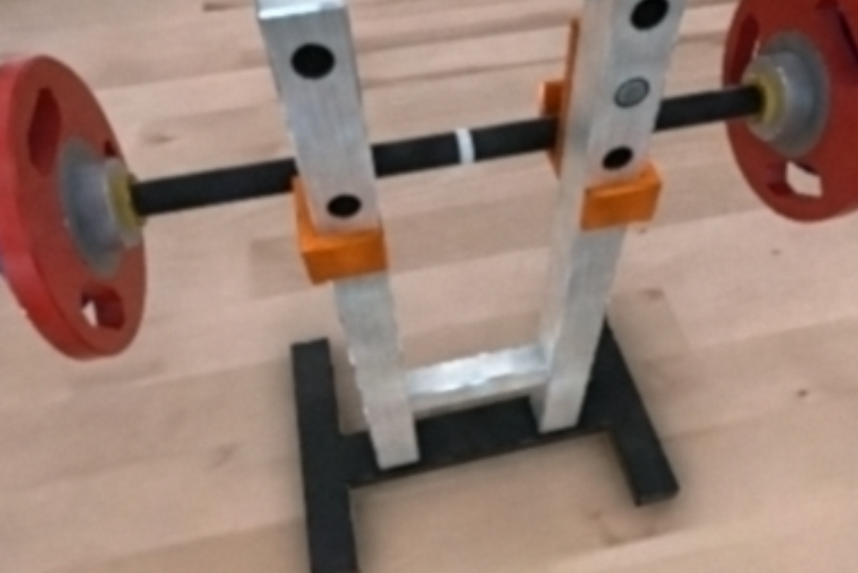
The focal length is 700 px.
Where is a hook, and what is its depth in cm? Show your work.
Pixel: (612, 198)
Edge pixels: (579, 225), (660, 180)
Apparent span = sqrt((660 - 579)^2 + (225 - 180)^2) = 93 px
Real span ≈ 2.9 cm
Depth = focal length * real span / apparent span = 700 * 2.9 / 93 = 21.8 cm
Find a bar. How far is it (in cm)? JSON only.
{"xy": [773, 105], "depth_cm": 24.8}
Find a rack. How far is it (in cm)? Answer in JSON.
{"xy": [573, 343], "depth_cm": 29.8}
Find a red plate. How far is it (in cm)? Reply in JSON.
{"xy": [854, 123], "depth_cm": 22.6}
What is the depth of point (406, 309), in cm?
42.9
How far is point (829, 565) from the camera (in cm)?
33.5
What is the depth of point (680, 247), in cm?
45.7
